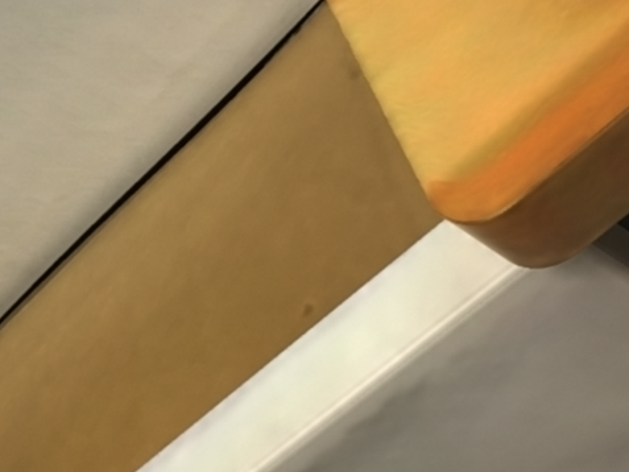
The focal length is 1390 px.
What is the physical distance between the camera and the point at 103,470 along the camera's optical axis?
0.923 feet

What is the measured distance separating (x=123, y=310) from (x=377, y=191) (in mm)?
74

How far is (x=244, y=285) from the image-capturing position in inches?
11.10

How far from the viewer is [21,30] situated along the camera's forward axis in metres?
0.30

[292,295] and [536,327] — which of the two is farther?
[292,295]

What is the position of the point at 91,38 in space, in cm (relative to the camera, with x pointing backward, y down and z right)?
(-30.7, -4.4, -5.0)

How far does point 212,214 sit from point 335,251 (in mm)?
48

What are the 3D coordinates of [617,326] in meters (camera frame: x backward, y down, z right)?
(-0.151, 0.010, 0.032)

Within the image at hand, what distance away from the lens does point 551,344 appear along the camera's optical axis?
0.15 m

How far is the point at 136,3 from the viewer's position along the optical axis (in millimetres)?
304

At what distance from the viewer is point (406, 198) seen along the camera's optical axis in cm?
25.9

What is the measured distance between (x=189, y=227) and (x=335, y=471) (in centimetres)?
16.0

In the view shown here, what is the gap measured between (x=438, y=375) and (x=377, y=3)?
4.0 centimetres

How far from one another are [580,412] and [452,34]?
0.05m

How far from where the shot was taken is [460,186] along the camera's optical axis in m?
0.13

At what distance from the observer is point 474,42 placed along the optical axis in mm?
138

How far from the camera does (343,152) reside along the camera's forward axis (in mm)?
281

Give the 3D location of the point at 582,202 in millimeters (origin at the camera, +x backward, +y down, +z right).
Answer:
(-130, -3, 25)

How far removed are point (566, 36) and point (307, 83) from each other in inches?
6.96
